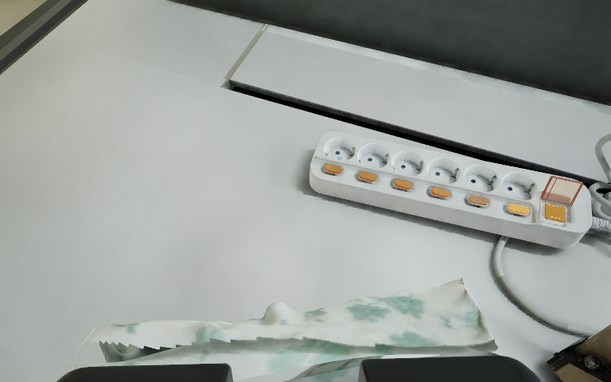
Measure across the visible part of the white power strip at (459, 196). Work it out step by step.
Real span: about 8.1 cm
Opposite edges: (453, 224), (468, 158)
Apparent span = sqrt((468 - 453)^2 + (224 - 158)^2) = 68 px
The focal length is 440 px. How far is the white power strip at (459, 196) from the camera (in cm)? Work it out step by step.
Depth = focal length * real span / apparent span = 440 * 8.1 / 68 = 52.4 cm
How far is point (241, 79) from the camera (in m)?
0.665
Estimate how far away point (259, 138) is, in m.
0.598
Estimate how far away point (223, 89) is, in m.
0.653
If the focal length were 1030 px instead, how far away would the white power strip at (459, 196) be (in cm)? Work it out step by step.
Depth = focal length * real span / apparent span = 1030 * 8.1 / 68 = 122.7 cm
